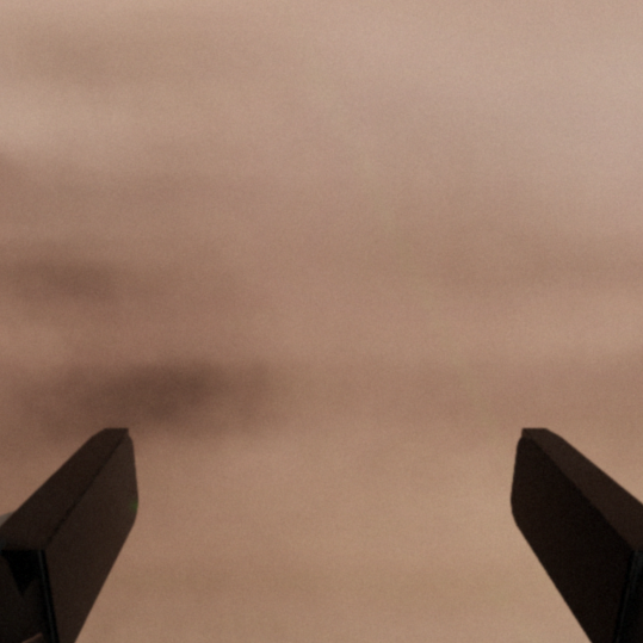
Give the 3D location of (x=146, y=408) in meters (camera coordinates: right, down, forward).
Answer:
(-0.094, 0.046, 0.253)

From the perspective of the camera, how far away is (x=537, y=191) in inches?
9.33

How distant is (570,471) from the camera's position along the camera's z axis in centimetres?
9.3

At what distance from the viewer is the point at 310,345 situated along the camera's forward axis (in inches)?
9.85

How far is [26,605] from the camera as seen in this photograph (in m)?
0.069

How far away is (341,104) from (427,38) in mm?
47

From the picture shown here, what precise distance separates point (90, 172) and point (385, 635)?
315mm

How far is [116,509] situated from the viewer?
0.098 metres

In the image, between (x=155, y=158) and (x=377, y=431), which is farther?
(x=377, y=431)

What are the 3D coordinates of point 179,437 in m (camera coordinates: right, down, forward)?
(-0.077, 0.063, 0.259)

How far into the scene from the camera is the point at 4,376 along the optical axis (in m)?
0.243

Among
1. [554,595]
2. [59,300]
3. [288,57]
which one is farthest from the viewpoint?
[554,595]

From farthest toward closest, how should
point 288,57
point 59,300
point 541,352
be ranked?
point 541,352
point 59,300
point 288,57

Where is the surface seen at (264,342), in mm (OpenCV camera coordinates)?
(-30, 11, 248)

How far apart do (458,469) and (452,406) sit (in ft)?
0.129

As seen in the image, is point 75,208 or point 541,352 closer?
point 75,208

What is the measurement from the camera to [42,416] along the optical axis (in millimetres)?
250

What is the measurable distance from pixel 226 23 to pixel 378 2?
68 millimetres

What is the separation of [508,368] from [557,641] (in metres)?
0.191

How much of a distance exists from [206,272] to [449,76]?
0.146m

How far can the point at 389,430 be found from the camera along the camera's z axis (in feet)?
0.874

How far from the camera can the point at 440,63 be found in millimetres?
218

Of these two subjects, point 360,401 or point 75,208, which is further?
point 360,401
